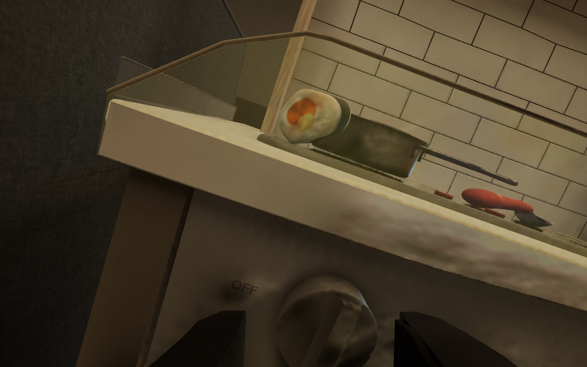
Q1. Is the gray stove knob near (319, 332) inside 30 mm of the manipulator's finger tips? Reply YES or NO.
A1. YES

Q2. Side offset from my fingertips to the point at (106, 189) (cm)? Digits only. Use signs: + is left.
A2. 25

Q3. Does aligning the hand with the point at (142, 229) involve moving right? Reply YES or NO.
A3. NO

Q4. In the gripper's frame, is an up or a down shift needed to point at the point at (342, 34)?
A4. up

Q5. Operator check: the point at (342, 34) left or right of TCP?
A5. right

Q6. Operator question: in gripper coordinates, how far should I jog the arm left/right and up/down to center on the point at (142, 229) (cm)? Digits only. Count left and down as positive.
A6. [7, -3]

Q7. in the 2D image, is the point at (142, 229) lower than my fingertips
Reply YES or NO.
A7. NO

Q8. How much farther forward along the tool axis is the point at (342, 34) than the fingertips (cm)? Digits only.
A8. 28

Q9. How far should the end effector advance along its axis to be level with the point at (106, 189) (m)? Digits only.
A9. 0.28

